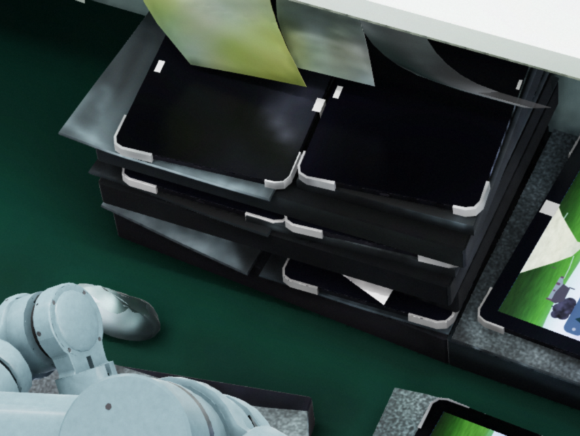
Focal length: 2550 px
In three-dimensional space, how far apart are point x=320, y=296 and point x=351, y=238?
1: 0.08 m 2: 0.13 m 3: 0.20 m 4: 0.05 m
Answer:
2
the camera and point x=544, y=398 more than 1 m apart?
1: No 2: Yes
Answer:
2
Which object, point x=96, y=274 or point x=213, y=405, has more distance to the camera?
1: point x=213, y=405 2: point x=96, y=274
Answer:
2
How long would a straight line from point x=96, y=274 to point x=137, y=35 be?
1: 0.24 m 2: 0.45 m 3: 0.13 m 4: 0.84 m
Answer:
1
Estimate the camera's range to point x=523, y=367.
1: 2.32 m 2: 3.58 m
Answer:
1
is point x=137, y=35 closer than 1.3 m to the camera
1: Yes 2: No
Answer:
2
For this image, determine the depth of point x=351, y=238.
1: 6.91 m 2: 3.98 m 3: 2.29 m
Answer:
3
